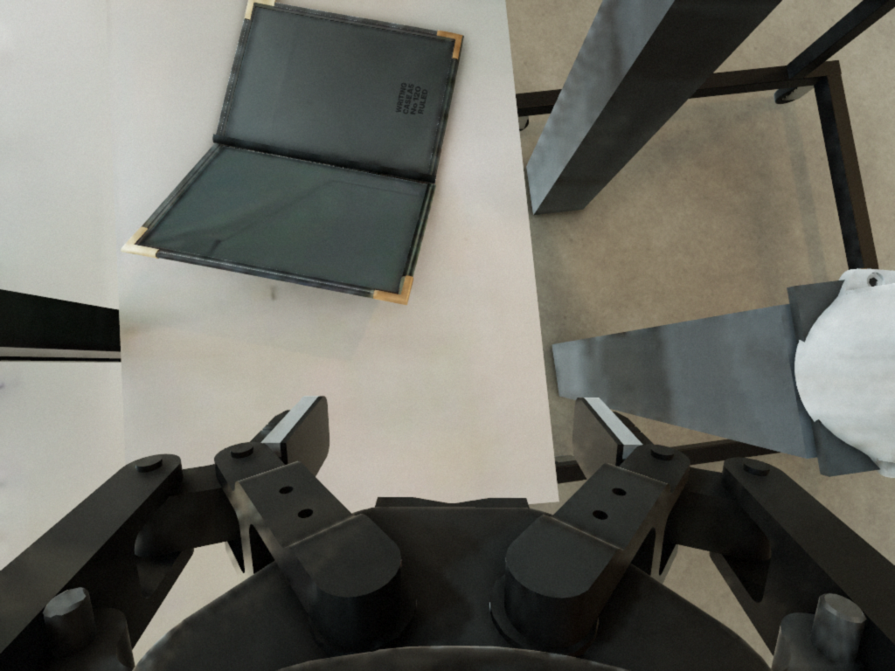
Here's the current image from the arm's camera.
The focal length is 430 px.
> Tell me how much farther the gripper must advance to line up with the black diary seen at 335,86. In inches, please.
about 12.5in
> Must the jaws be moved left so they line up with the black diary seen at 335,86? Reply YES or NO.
YES
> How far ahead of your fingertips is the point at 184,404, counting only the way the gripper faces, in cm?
about 23.2cm
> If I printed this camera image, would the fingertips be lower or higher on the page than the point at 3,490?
higher
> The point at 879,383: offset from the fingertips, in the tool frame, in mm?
325mm to the right, 44mm down and 165mm forward
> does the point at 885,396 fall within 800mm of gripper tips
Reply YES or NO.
YES
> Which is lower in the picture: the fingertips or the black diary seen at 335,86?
the fingertips
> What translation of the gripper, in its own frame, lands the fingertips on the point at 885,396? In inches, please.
12.9in to the right, 2.1in down and 6.3in forward
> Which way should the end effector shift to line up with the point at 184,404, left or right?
left
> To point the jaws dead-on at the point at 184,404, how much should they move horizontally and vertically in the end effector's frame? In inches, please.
9.8in to the left and 3.5in down
